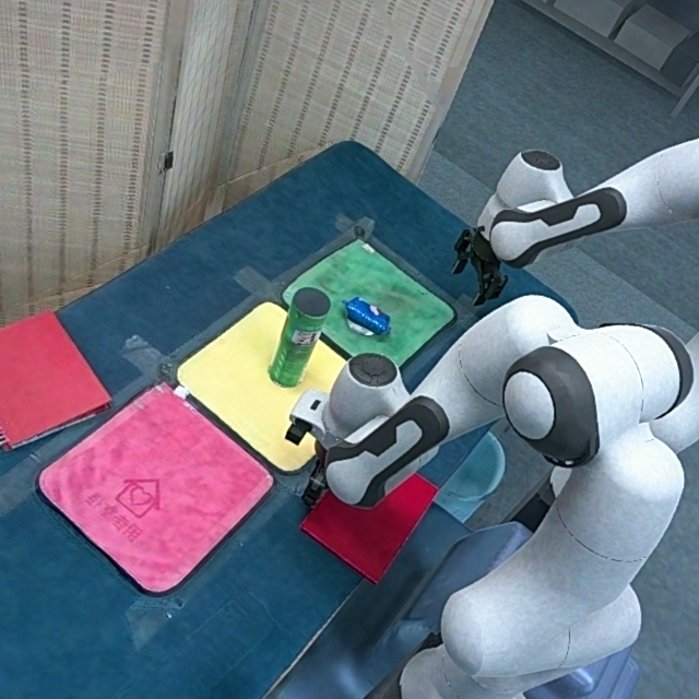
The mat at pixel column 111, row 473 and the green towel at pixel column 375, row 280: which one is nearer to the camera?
Pretty sure it's the mat.

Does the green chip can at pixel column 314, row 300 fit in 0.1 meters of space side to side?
yes

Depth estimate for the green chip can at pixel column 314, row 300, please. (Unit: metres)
About 1.42 meters from the camera.

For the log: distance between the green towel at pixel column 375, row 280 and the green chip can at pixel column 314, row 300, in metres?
Somewhere around 0.35 meters.

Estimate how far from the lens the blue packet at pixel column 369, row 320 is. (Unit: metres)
The depth is 1.61 meters.

